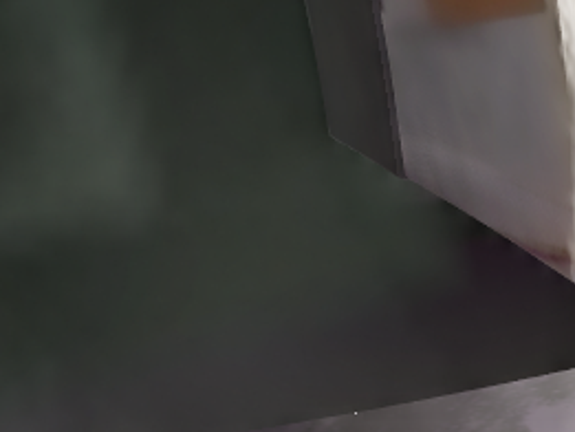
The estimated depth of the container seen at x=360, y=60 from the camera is 0.690 meters.
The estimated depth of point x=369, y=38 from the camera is 0.638 meters.
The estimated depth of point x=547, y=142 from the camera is 0.355 meters.
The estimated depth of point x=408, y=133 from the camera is 0.600 meters.
